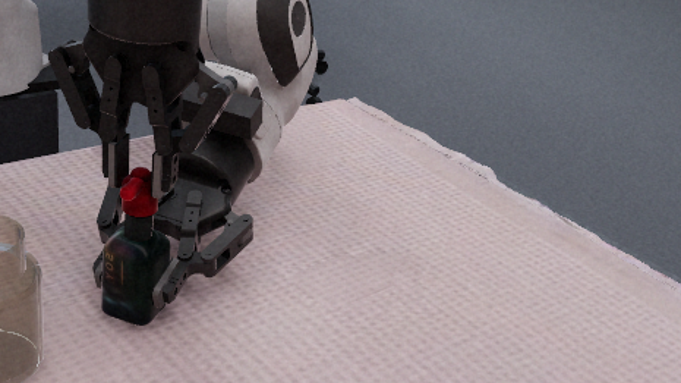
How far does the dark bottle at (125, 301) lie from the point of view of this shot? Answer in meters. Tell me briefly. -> The range from the camera to the dark bottle at (125, 301) is 0.660 m.
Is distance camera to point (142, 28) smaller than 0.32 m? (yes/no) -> no
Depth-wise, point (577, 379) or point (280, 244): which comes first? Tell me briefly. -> Between point (577, 379) and point (280, 244), the one more in the foreground is point (577, 379).
